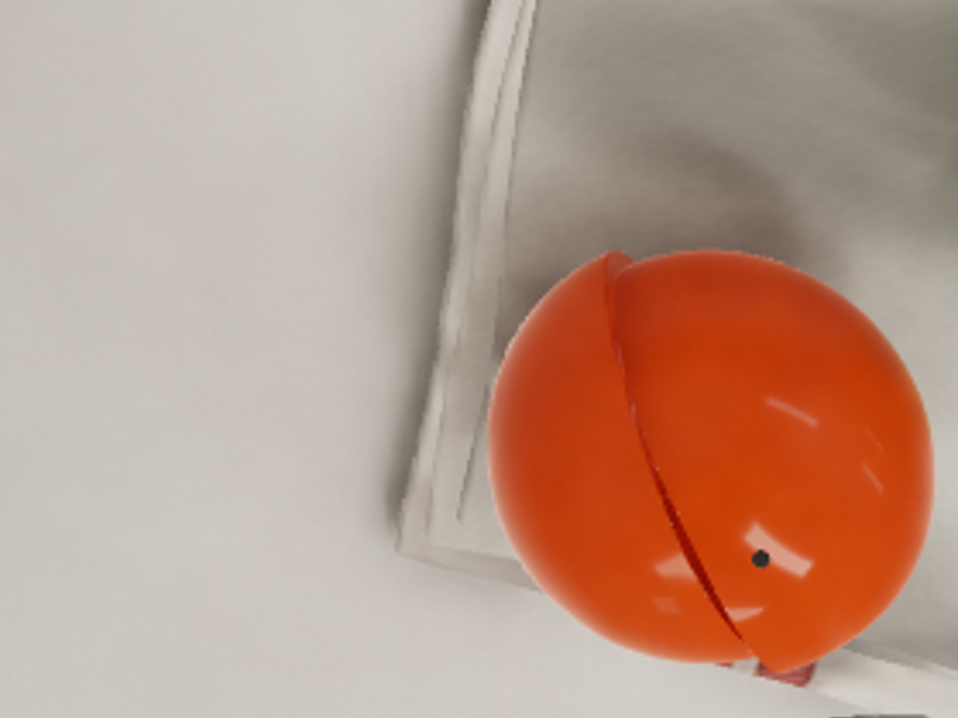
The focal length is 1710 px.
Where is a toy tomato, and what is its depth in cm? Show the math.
Pixel: (640, 544)
Opposite edges: (488, 462), (936, 462)
Apparent size = 936 - 488 = 448 px
Actual size ~ 5.7 cm
Depth = focal length * actual size / apparent size = 1710 * 5.7 / 448 = 21.8 cm
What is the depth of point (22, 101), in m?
0.249
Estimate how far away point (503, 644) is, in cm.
30.1
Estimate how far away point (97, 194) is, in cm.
25.7
